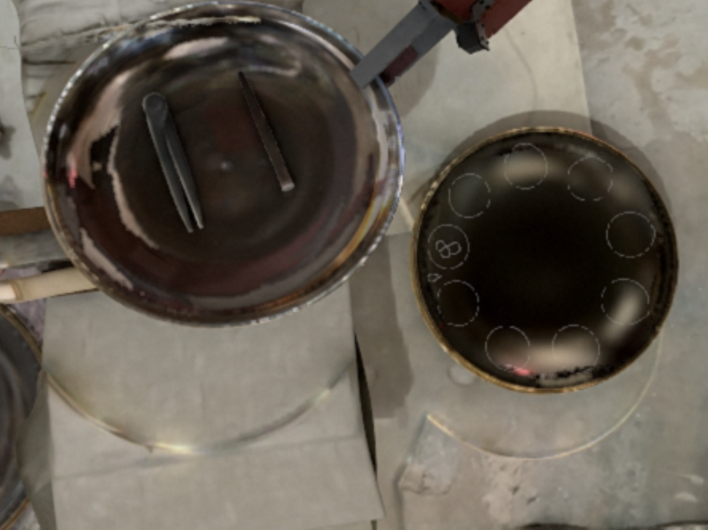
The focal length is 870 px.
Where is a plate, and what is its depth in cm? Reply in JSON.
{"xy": [306, 239], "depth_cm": 77.3}
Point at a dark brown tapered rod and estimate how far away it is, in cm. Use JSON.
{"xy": [277, 163], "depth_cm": 79.5}
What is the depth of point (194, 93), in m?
0.830
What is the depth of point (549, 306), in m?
1.081
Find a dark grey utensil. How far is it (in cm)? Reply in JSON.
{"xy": [167, 142], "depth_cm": 80.3}
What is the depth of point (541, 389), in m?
1.041
